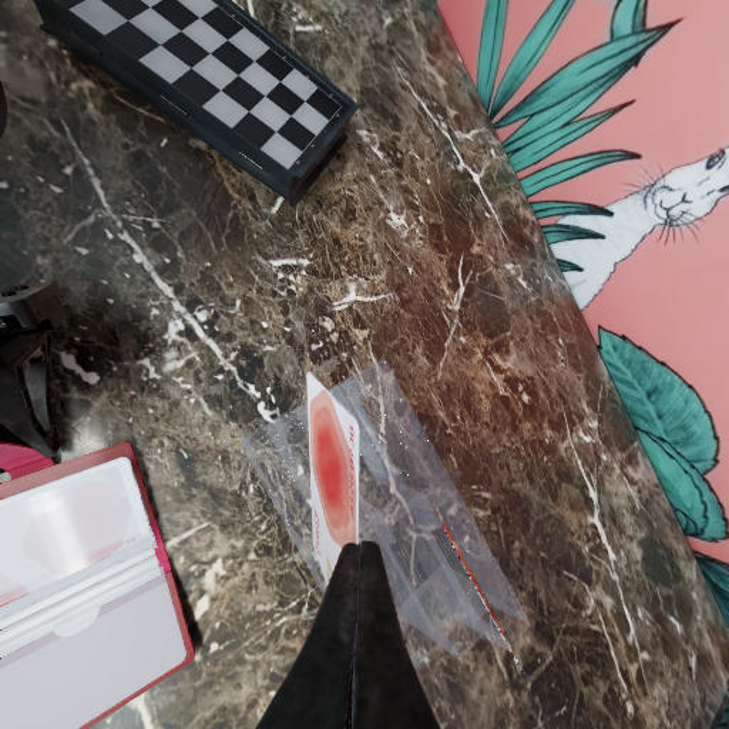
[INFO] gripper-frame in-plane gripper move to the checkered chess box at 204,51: left: 5.7 inches, up: 9.8 inches
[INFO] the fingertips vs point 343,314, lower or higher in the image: lower
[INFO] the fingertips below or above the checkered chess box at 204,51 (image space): below
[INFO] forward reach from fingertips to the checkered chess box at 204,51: 11.2 inches
